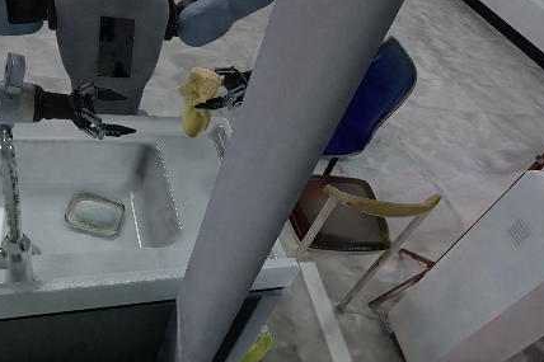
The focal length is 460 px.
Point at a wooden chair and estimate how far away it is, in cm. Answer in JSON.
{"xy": [319, 216], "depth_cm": 141.3}
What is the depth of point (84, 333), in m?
0.882
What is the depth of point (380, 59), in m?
1.907
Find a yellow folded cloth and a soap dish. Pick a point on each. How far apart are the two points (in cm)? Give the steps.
Yellow folded cloth: pixel (198, 85), depth ≈ 92.8 cm
Soap dish: pixel (117, 207), depth ≈ 113.4 cm
Gap in the image plane ≈ 32.4 cm
Depth gap = 113.4 - 92.8 = 20.6 cm
Distance = √(gap in the image plane² + depth gap²) = √(32.4² + 20.6²) = 38.4 cm
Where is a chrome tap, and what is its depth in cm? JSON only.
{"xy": [13, 248], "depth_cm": 70.8}
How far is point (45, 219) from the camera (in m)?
1.067
